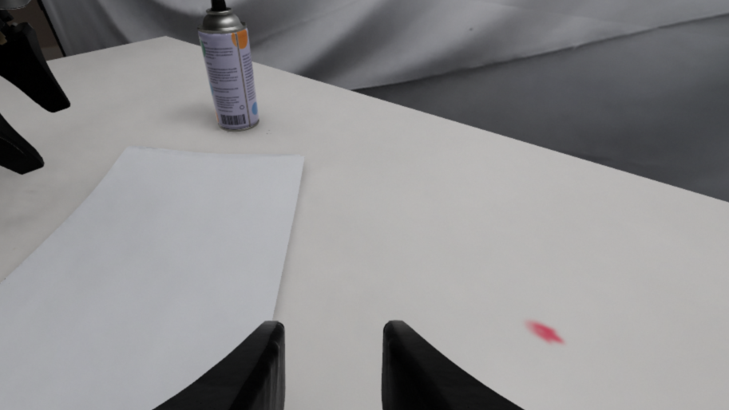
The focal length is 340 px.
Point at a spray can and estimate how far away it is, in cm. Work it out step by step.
Position in the image: (228, 103)
Endpoints: (206, 68), (251, 58)
Size in the image = sqrt((251 - 206)^2 + (68 - 58)^2) = 46 px
True size ≈ 5.8 cm
Distance = focal length * true size / size in the image = 340 * 5.8 / 46 = 42.9 cm
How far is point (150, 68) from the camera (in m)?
0.702
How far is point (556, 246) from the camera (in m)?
0.302
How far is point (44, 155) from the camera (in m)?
0.425
